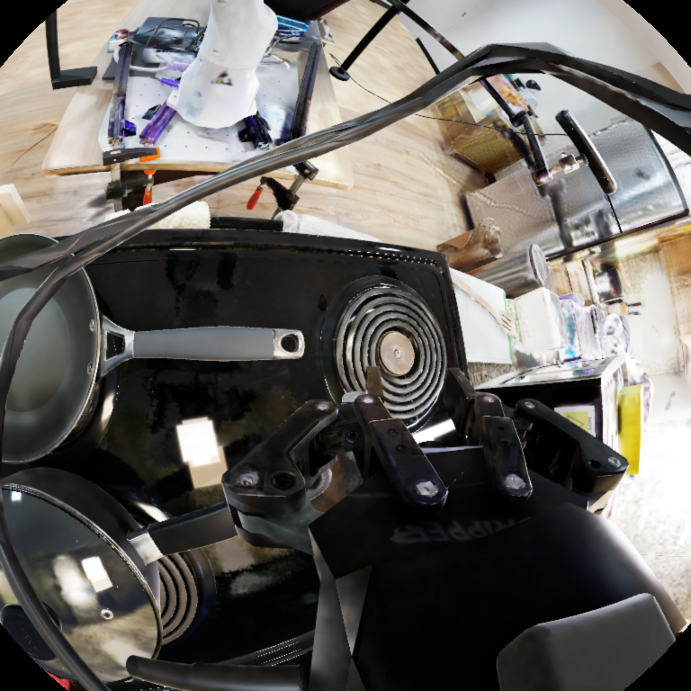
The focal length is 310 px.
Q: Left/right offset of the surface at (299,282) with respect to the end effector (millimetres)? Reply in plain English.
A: The horizontal offset in the image from the tool tip to the surface at (299,282) is 105 millimetres left.
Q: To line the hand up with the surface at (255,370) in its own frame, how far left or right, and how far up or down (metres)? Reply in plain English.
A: The in-plane displacement from the gripper axis to the surface at (255,370) amounts to 0.143 metres left and 0.057 metres down.
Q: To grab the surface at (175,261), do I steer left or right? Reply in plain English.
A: Relative to my fingers, the surface at (175,261) is on my left.
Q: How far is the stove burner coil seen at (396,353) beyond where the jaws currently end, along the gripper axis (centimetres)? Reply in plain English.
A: The fingertips would draw level with the stove burner coil seen at (396,353) after a forward move of 24.5 centimetres.
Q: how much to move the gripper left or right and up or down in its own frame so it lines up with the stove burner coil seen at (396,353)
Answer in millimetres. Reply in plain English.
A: Aligning the claw with the stove burner coil seen at (396,353) in the gripper frame takes 24 millimetres right and 71 millimetres down.
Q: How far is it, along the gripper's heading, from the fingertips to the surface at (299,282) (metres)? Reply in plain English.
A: Depth-wise, along the approach, the surface at (299,282) lies in front of the fingers by 0.221 metres.
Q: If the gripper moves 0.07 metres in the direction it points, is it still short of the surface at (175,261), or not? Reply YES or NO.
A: YES
